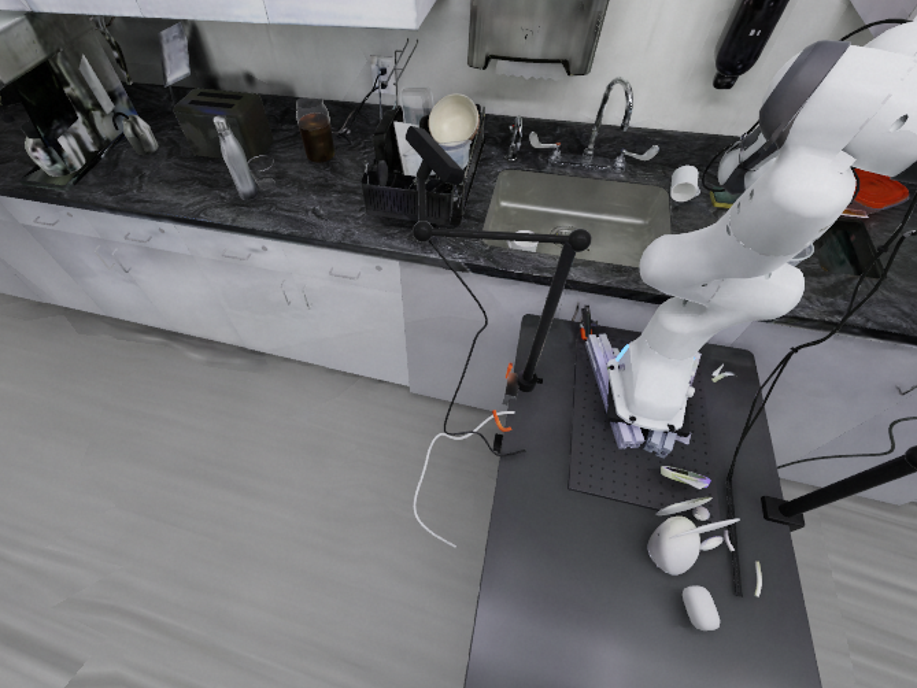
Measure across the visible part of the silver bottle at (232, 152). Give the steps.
Real span ≈ 26.0 cm
Opposite edges: (219, 115), (249, 199)
Span in pixels = √((249 − 219)² + (199 − 115)²) = 89 px
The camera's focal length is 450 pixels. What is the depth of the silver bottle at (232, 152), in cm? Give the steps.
Distance = focal length × real span / span in pixels = 450 × 26.0 / 89 = 131.5 cm
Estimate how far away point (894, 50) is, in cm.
53.0
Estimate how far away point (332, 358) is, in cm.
196.1
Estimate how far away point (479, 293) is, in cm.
137.0
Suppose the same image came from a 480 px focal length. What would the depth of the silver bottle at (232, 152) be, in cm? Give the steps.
Distance = focal length × real span / span in pixels = 480 × 26.0 / 89 = 140.2 cm
